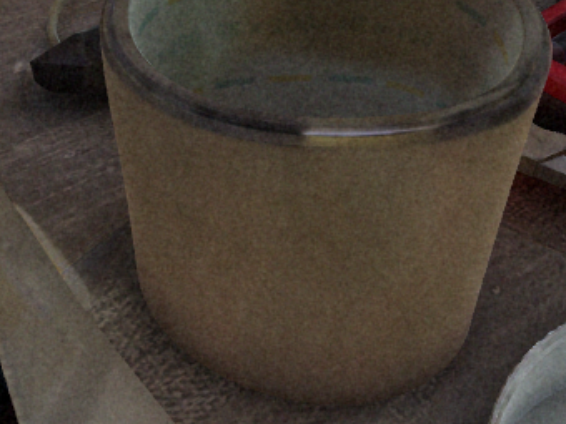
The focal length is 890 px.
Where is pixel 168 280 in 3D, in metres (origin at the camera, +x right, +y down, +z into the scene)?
(-0.025, 0.015, 0.196)

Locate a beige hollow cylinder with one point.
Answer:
(392,147)

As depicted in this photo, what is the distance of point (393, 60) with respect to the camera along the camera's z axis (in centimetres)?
22.4

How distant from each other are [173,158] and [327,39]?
77 mm

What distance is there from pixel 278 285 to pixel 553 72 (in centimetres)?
12.9

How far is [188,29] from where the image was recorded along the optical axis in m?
0.208

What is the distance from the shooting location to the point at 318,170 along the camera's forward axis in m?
0.151

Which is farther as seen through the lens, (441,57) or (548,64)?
(441,57)

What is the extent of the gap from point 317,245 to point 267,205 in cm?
1.4

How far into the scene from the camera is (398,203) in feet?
0.520

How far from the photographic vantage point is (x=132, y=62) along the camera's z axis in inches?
6.35

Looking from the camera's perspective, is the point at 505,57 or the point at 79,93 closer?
the point at 505,57

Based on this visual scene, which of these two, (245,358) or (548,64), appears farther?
(245,358)

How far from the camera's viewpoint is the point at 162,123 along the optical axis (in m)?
0.157

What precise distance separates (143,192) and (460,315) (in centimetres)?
7.4

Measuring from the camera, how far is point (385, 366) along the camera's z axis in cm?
19.4

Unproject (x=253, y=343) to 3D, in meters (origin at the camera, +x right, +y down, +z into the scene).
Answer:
(-0.006, 0.028, 0.192)

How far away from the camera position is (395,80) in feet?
0.747
